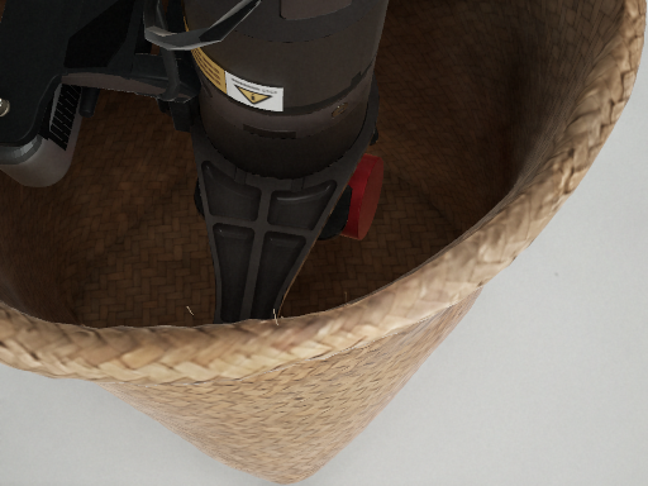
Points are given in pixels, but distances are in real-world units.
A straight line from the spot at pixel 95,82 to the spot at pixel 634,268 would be 31.0 cm long.
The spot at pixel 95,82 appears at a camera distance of 29.8 cm.
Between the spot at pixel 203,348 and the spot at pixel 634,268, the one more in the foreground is the spot at pixel 203,348.
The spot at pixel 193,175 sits 52.9 cm from the camera.
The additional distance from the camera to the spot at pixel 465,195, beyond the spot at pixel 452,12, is 7.8 cm.
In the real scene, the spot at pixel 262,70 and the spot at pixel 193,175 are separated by 27.4 cm, point to point.
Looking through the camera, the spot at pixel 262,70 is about 26.0 cm away.
